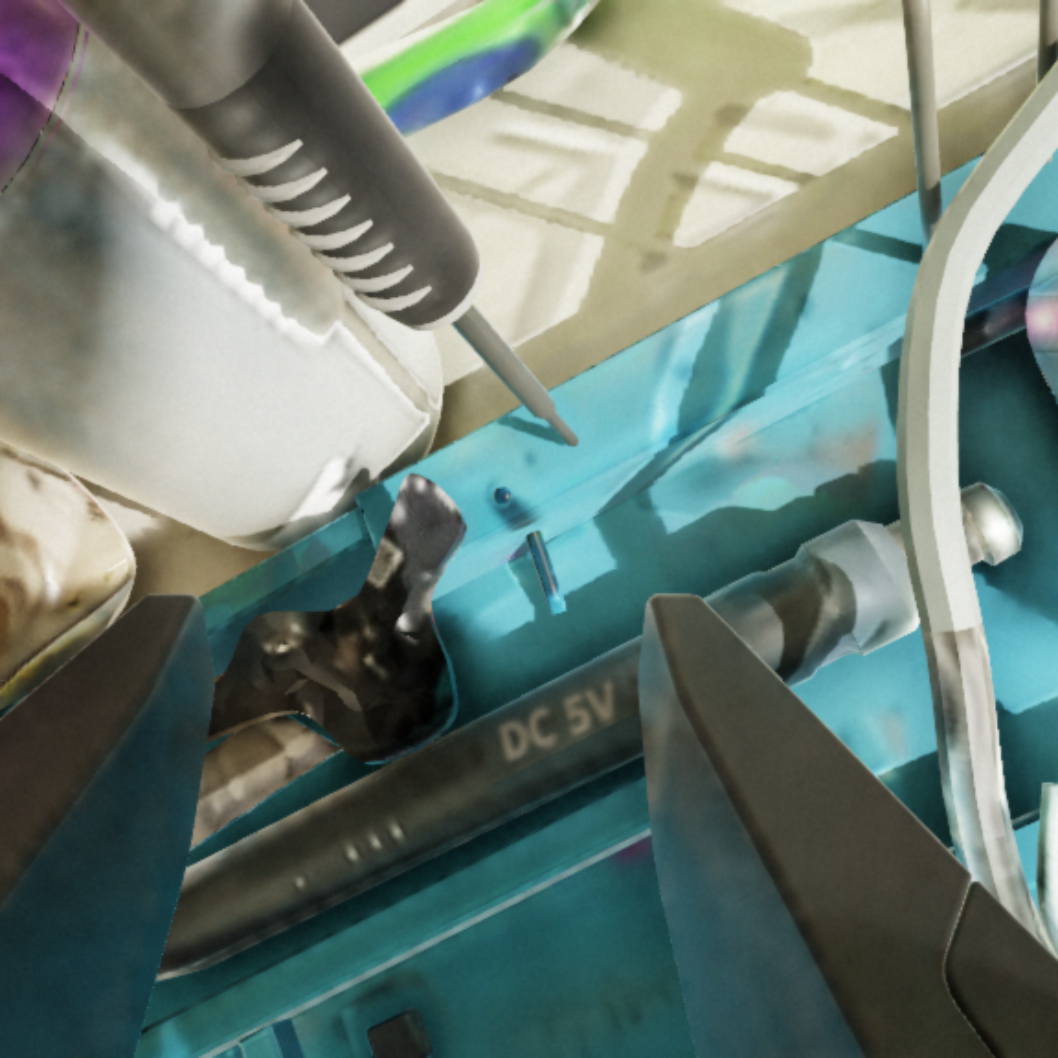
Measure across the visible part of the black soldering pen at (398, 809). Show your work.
Actual size ~ 1.2 cm
Edges: (378, 769), (425, 861)
Size in the image = sqrt((425 - 378)**2 + (861 - 769)**2) = 103 px
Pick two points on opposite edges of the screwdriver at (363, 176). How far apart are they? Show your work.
Actual size ~ 1.2 cm
Edges: (297, 241), (403, 138)
Size in the image = sqrt((403 - 297)**2 + (241 - 138)**2) = 148 px
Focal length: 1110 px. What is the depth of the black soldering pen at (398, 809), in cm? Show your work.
Depth = focal length * actual size / size in the image = 1110 * 1.2 / 103 = 12.9 cm
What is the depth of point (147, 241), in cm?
9.3
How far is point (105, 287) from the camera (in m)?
0.092
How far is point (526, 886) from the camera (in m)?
0.123
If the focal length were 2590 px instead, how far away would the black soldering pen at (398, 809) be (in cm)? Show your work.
Depth = focal length * actual size / size in the image = 2590 * 1.2 / 103 = 30.2 cm
